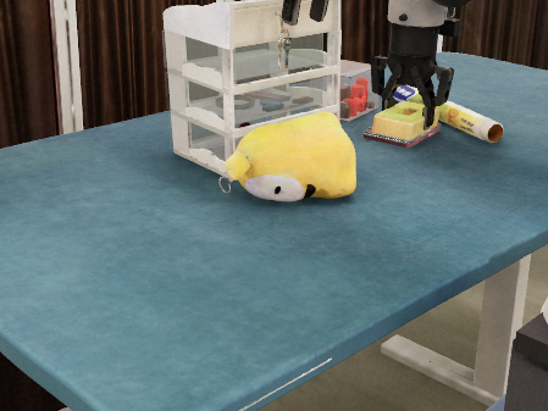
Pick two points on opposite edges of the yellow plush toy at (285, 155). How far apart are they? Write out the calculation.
Physical span ≈ 10.4 cm
Edge pixels: (283, 122), (289, 201)
Span in the image = sqrt((289 - 283)^2 + (201 - 122)^2) = 79 px
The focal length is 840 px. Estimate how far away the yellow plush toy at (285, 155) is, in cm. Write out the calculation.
Distance from the camera = focal length * physical span / span in the image = 840 * 10.4 / 79 = 110.6 cm
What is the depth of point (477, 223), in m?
1.04
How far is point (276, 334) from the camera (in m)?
0.78
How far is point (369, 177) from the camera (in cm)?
118.4
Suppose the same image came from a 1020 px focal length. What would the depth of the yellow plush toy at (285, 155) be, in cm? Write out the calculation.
Distance from the camera = focal length * physical span / span in the image = 1020 * 10.4 / 79 = 134.3 cm
